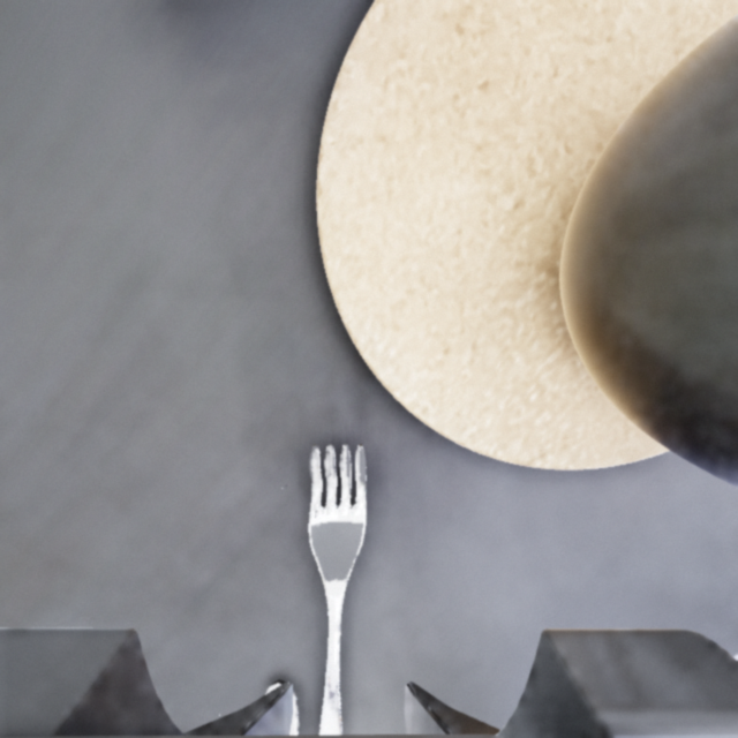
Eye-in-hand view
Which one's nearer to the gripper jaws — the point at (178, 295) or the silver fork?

The silver fork

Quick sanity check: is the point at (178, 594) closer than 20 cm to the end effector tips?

Yep

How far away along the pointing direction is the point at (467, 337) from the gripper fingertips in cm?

2.4 cm

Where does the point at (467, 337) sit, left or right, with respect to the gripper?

Right

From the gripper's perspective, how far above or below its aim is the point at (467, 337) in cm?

Up: 11.6 cm

